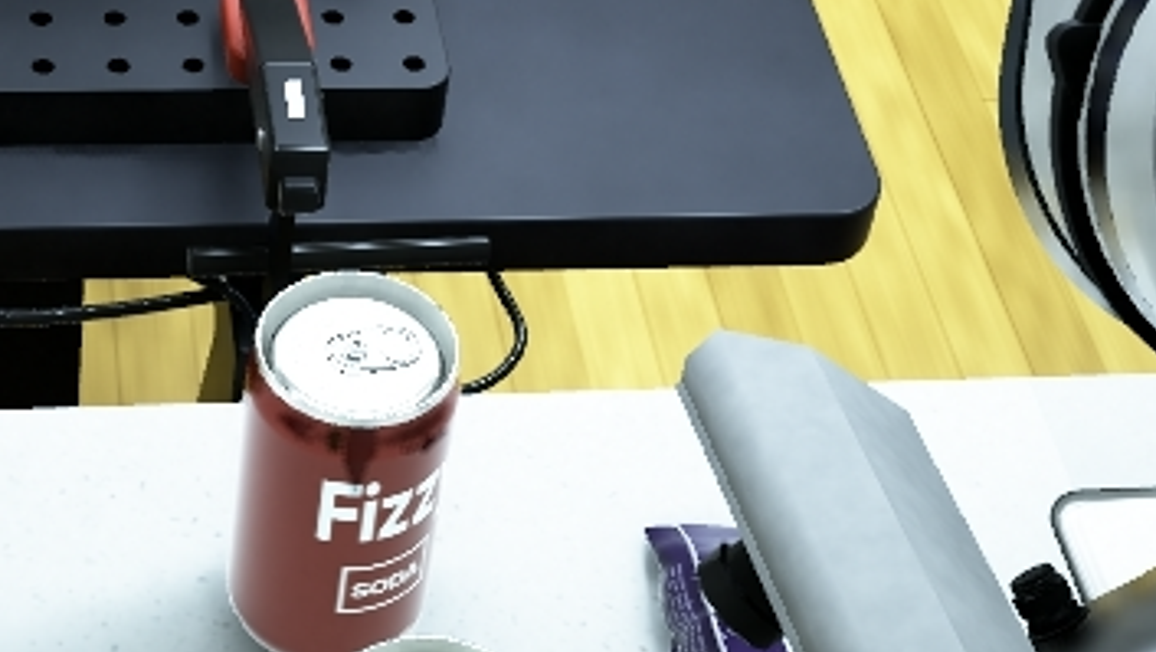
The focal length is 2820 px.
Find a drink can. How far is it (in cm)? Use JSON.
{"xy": [368, 378], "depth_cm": 72.0}
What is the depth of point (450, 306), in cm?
211.2
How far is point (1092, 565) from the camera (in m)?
0.825
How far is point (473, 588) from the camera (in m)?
0.799
